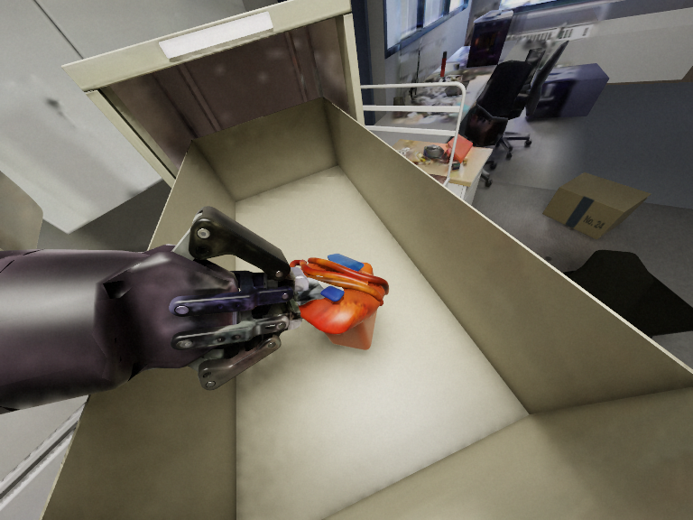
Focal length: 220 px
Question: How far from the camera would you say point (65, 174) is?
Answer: 63.0 centimeters

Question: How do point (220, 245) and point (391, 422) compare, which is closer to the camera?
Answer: Point (220, 245)

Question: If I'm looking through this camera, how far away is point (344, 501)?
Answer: 21.1 centimeters

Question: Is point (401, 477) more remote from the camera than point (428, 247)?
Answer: No

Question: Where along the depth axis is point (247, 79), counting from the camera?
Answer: 83.9 centimeters

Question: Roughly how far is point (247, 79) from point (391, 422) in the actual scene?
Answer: 115.2 centimeters

